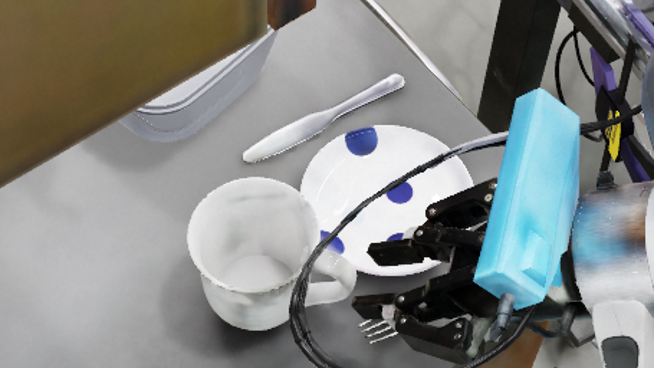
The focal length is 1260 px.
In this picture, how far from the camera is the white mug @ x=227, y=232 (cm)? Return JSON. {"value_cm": 93.9}
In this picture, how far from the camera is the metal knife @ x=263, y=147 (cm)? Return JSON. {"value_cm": 103.5}
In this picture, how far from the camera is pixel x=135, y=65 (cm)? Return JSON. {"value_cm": 41.1}
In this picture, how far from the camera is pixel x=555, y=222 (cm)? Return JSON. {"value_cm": 73.0}
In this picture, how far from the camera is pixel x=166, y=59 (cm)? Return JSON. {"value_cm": 42.0}
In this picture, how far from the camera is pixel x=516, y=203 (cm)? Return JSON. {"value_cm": 71.5}
